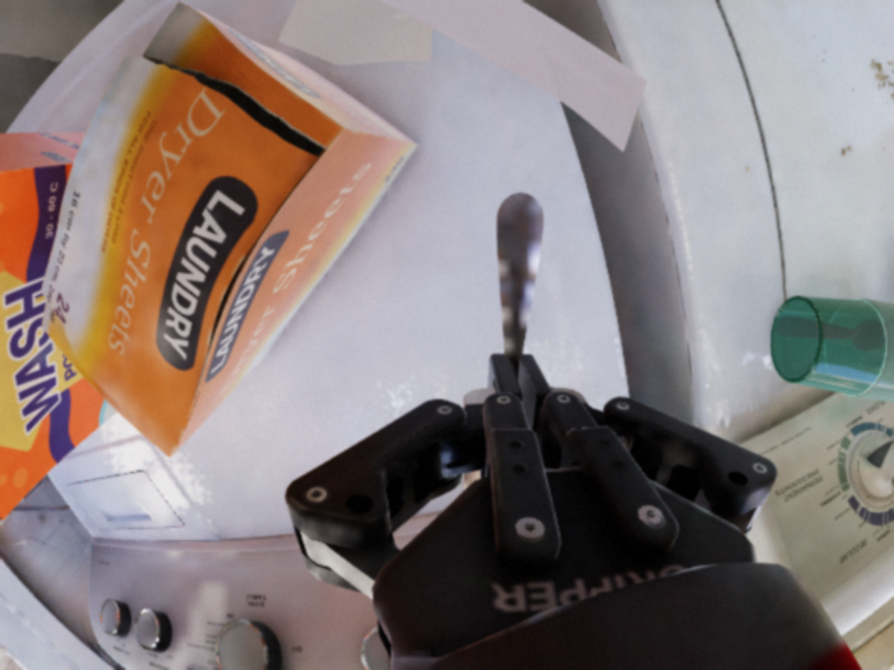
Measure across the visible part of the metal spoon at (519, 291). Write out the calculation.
Real span: about 6.3 cm
Opposite edges: (519, 192), (519, 356)
Apparent span = 356 - 192 = 164 px
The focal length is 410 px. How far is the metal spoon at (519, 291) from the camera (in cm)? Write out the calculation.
Depth = focal length * real span / apparent span = 410 * 6.3 / 164 = 15.8 cm
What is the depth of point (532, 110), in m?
0.22
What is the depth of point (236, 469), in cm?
32.6
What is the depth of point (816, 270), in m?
0.24
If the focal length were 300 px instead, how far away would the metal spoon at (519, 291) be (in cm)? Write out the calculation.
Depth = focal length * real span / apparent span = 300 * 6.3 / 164 = 11.5 cm
